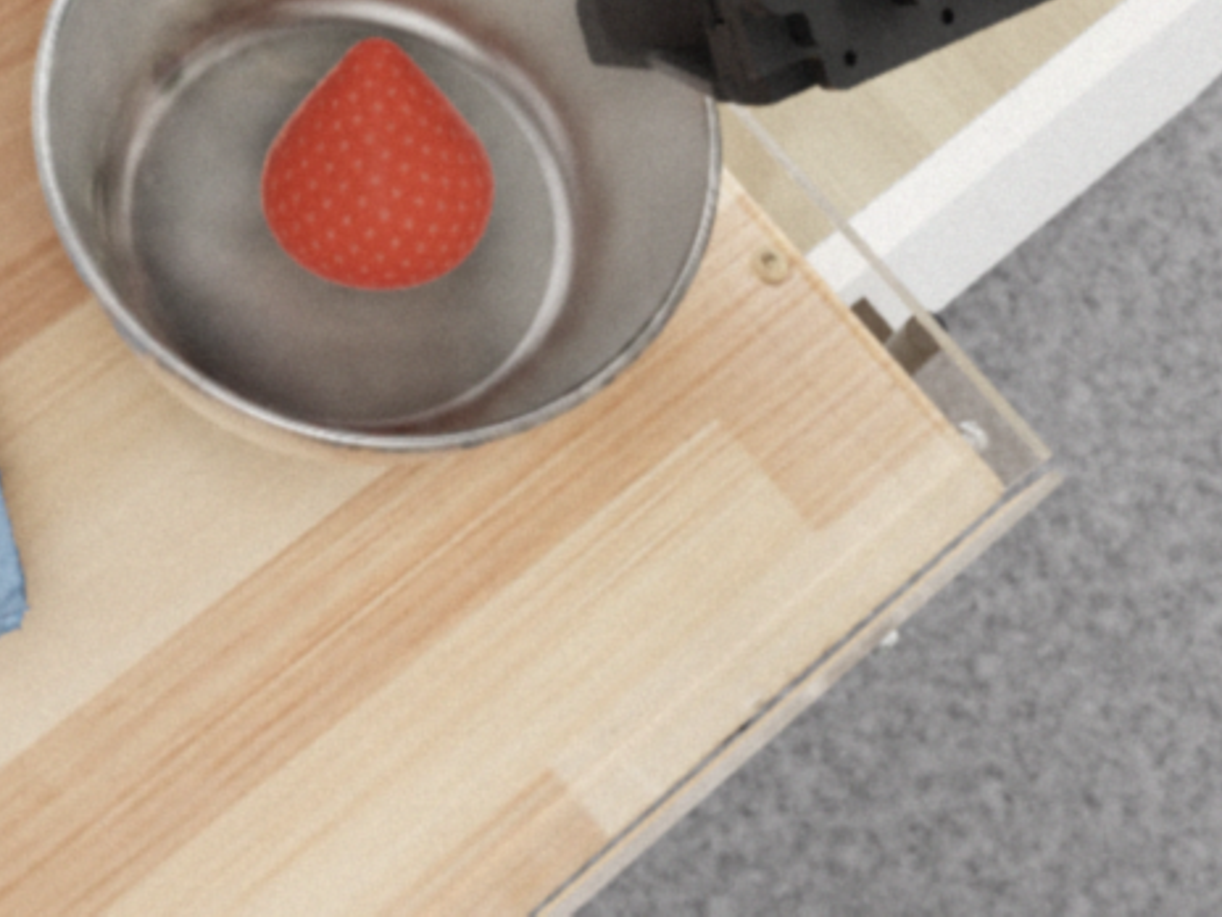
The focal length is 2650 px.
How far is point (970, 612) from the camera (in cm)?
114.7
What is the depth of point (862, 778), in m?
1.114
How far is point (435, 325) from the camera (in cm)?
49.3
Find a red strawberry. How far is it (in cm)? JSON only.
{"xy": [367, 222], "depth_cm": 46.0}
